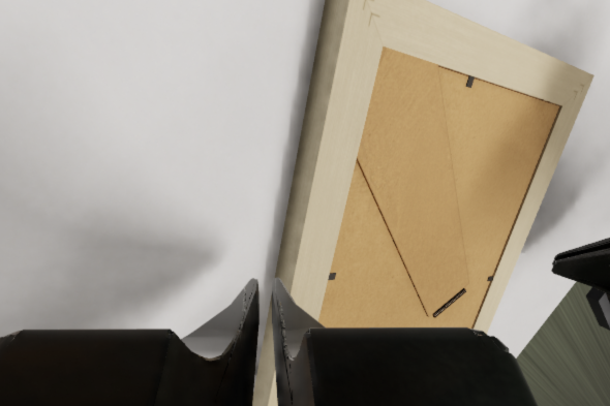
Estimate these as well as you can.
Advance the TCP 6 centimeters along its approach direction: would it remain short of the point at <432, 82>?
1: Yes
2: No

1

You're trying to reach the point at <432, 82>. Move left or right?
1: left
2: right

2

